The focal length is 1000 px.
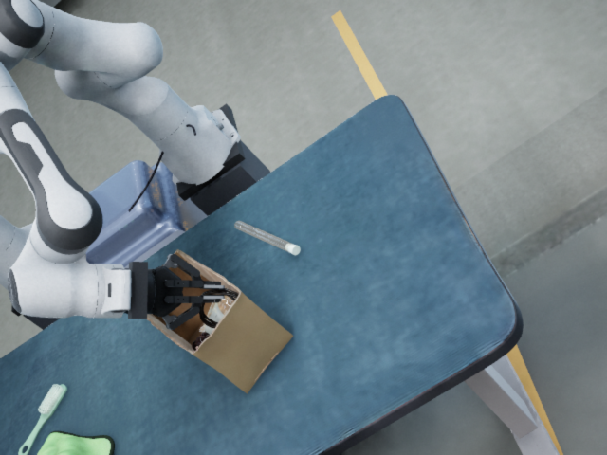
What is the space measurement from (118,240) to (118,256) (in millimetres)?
45

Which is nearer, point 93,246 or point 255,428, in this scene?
point 255,428

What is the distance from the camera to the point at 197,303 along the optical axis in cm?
168.2

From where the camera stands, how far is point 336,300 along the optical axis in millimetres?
1768

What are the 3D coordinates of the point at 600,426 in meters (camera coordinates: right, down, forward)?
(0.650, 0.434, 2.179)

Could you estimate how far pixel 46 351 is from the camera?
2.194 meters

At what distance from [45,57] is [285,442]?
84.8 cm

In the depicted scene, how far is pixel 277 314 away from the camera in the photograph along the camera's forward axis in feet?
6.023

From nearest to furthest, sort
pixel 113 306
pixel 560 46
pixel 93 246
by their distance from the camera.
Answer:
pixel 113 306, pixel 93 246, pixel 560 46

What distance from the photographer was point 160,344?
6.494 ft

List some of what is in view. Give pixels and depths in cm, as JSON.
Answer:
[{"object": "light green brush", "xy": [51, 398], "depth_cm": 205.0}, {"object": "clear tube", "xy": [280, 242], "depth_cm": 192.1}]

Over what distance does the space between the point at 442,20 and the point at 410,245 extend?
1814mm

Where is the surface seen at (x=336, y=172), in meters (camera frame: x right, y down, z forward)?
(0.065, -0.108, 1.980)

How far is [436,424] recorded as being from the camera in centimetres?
242.8

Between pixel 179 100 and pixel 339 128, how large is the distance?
1.147 feet

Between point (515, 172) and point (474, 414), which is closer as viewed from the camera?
point (474, 414)

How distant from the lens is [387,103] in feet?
6.617

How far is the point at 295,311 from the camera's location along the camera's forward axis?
1.813 meters
